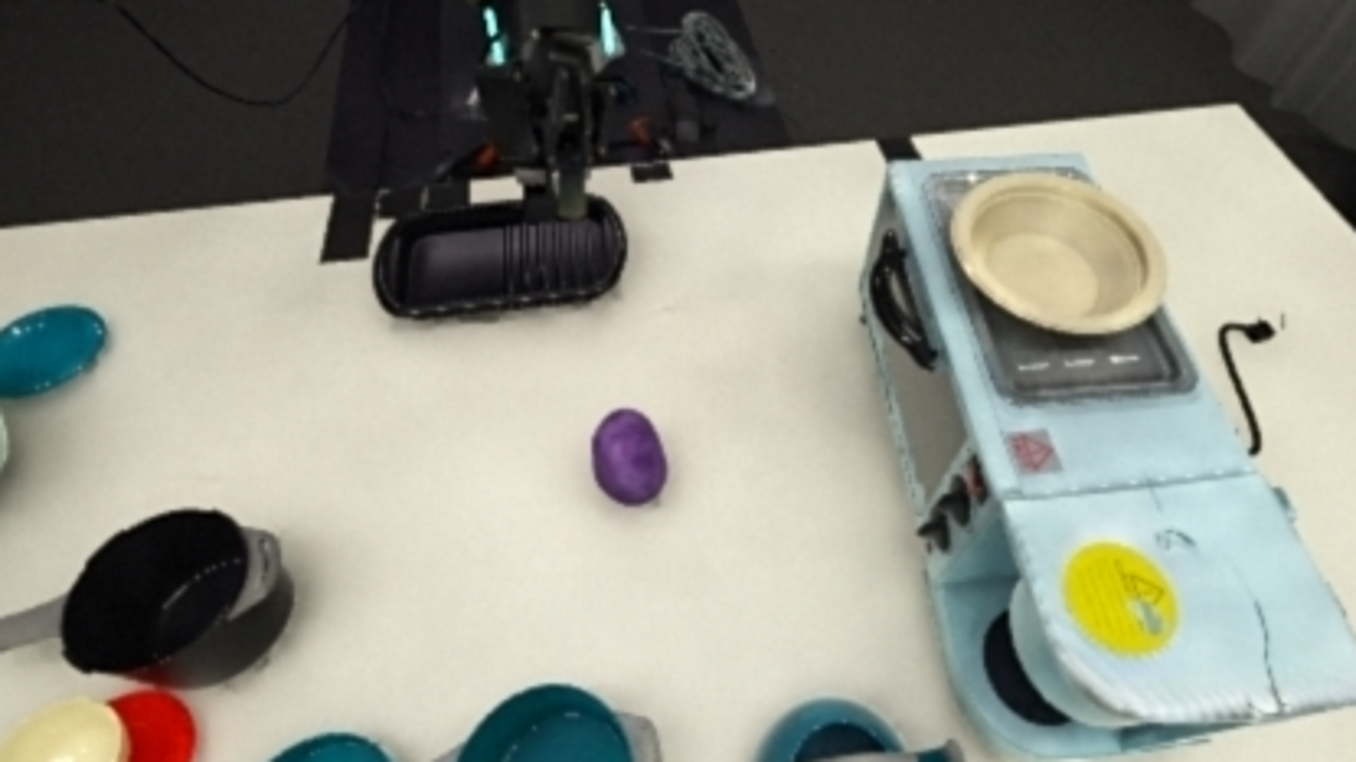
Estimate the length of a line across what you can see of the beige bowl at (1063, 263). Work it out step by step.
Real span ≈ 15.7 cm
Edge pixels: (960, 202), (1159, 302)
Apparent span = √((1159 − 960)² + (302 − 202)²) = 223 px
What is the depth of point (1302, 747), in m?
0.558
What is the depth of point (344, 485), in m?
0.630
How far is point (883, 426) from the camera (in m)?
0.699
